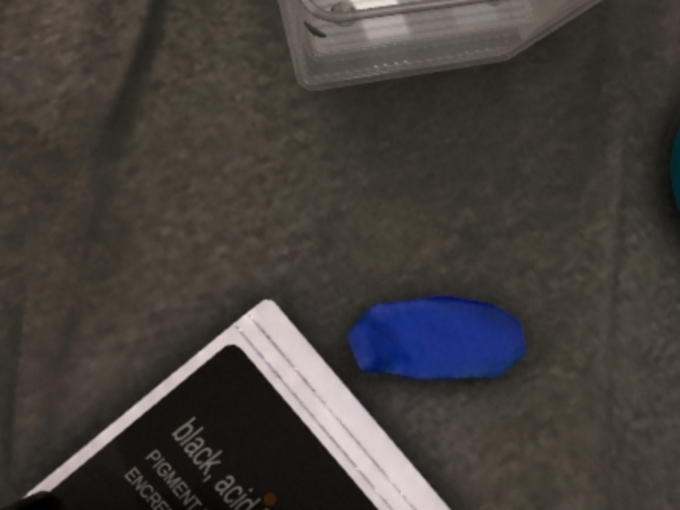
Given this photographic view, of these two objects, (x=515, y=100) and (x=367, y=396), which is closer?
(x=367, y=396)

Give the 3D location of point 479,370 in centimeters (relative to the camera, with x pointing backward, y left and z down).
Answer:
(-27.6, -4.7, 3.9)

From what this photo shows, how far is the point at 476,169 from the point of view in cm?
29.5

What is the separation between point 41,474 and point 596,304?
19.2 centimetres

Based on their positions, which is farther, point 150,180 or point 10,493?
point 150,180

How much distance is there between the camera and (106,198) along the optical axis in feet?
0.885

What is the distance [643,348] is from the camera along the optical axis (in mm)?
294

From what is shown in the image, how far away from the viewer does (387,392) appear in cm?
27.4

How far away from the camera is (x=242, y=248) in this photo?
0.276 m

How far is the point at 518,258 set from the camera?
0.292 metres

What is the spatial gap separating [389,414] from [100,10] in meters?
0.163

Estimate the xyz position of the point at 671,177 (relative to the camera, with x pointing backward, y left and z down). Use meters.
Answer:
(-0.304, -0.121, -0.028)

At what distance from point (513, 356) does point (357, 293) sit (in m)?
0.057

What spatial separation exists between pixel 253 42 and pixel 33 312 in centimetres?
11.6

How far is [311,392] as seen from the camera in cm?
25.5

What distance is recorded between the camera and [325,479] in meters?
0.249

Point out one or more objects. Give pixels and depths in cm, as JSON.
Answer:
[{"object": "clear bin", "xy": [343, 53], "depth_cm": 24.4}]

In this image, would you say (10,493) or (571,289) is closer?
(10,493)
